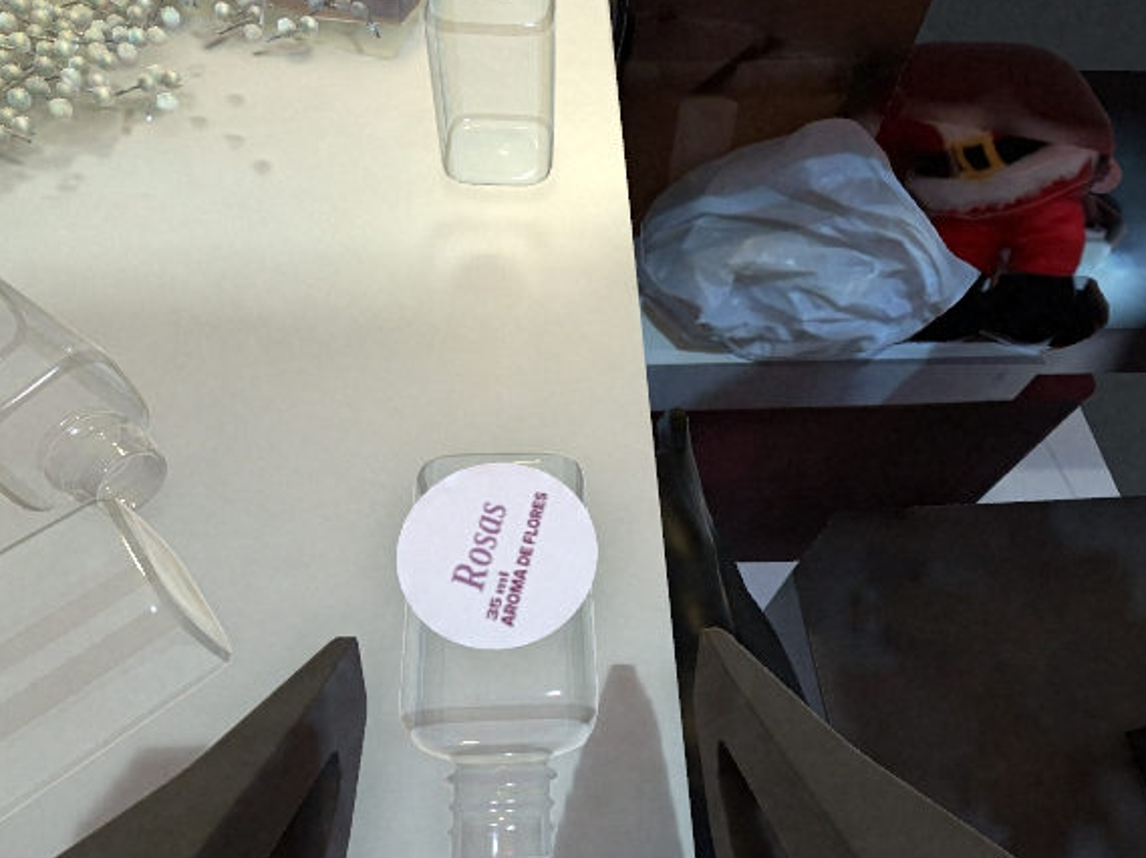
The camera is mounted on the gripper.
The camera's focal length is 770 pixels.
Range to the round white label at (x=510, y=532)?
roughly 11.7 centimeters
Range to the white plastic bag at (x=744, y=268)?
roughly 57.1 centimeters
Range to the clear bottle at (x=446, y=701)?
roughly 10.5 centimeters
